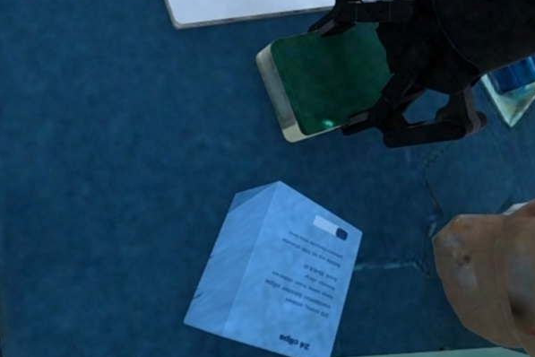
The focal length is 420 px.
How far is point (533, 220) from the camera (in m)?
0.287
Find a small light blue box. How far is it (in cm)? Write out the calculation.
Pixel: (271, 282)
Edge pixels: (254, 346), (300, 193)
Span in pixels = √((300 − 254)² + (346 − 193)²) = 160 px
Actual span ≈ 9.0 cm
Distance = focal length × actual span / span in pixels = 420 × 9.0 / 160 = 23.6 cm
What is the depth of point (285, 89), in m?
0.297
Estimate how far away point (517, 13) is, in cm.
18.8
